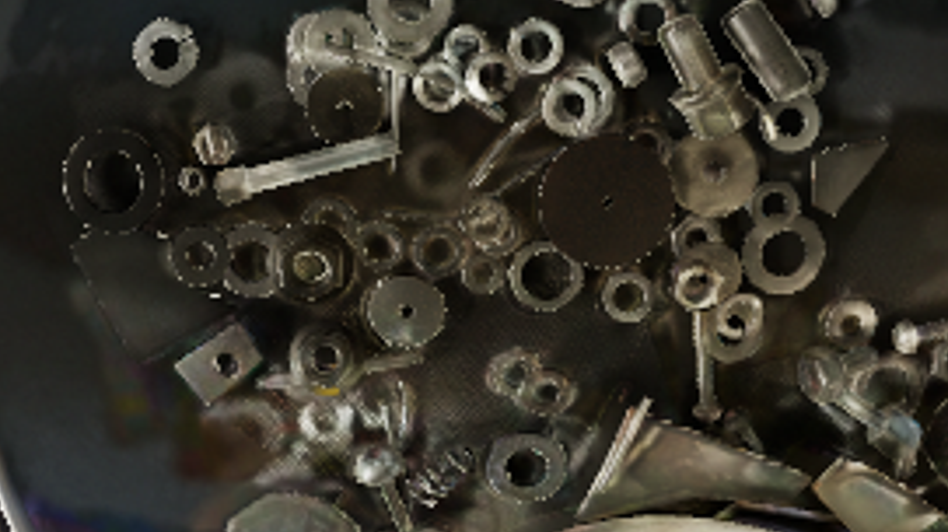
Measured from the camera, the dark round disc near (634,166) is 18.6 centimeters away.
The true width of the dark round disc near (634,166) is 2.6 centimeters.
